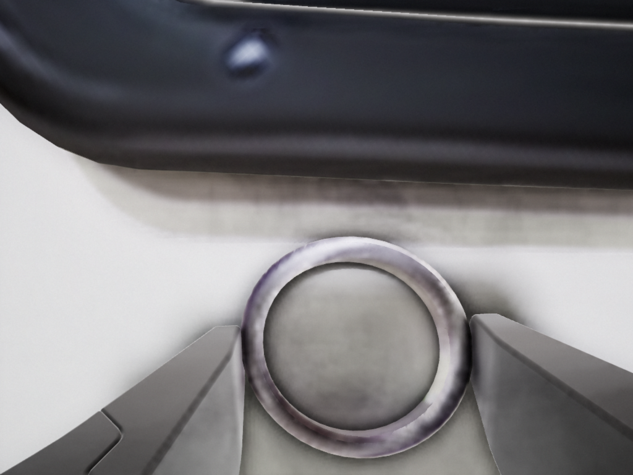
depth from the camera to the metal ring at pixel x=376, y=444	108 mm
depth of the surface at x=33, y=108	80 mm
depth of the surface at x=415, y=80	83 mm
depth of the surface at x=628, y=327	117 mm
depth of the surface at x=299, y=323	115 mm
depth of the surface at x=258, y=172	83 mm
